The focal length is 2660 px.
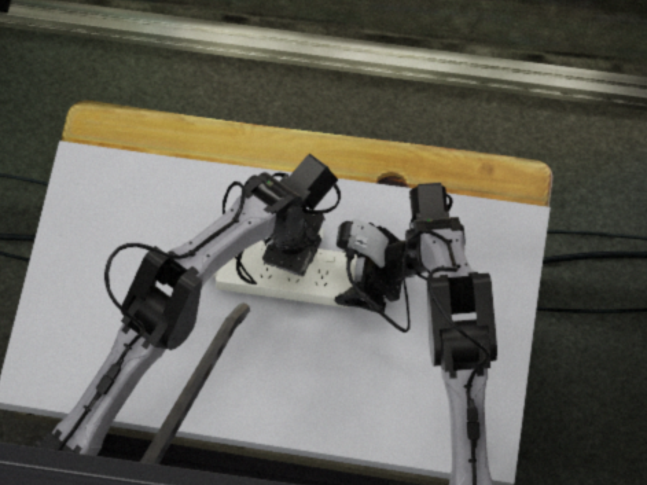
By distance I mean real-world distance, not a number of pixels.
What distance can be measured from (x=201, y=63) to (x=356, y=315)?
114.3 cm

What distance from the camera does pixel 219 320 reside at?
4156 millimetres

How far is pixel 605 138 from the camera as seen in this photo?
16.721ft

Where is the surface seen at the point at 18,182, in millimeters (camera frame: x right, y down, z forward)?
(-574, -114, 5014)

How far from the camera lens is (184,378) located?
13.449 ft

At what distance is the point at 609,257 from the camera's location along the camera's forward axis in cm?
494.2

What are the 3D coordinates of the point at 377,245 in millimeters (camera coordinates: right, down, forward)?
(82, 4, 4091)

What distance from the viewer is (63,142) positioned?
433.1 cm

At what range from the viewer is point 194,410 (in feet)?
13.35

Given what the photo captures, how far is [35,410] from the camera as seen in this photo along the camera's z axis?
13.350 feet

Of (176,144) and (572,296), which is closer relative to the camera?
(176,144)

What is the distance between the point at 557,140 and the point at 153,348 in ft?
4.88

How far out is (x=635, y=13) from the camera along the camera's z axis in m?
5.26

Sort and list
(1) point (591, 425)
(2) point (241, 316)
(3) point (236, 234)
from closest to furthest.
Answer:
1. (2) point (241, 316)
2. (3) point (236, 234)
3. (1) point (591, 425)

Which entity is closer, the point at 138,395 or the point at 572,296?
the point at 138,395

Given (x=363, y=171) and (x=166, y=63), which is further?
(x=166, y=63)

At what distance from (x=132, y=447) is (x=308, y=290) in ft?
1.23

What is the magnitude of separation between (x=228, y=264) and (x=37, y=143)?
992 millimetres

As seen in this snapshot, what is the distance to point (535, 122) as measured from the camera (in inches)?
201.28

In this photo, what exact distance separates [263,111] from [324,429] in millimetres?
1190

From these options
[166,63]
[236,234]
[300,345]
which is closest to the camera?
[236,234]

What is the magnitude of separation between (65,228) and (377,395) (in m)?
0.58

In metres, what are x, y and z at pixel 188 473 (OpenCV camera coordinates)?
(-0.120, 0.206, 2.381)
